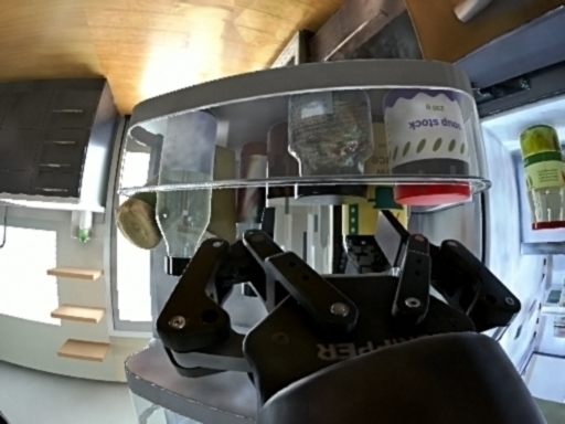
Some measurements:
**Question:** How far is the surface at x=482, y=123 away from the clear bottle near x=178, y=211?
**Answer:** around 41.0 cm

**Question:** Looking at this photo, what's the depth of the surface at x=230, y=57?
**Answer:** around 132.5 cm

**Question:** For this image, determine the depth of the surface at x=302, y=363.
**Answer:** around 6.1 cm

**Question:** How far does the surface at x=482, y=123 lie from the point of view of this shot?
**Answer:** around 27.9 cm

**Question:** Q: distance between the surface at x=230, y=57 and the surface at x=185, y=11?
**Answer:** around 44.5 cm

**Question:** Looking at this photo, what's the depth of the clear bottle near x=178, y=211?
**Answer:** around 20.2 cm

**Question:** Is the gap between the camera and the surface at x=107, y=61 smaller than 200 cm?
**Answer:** yes

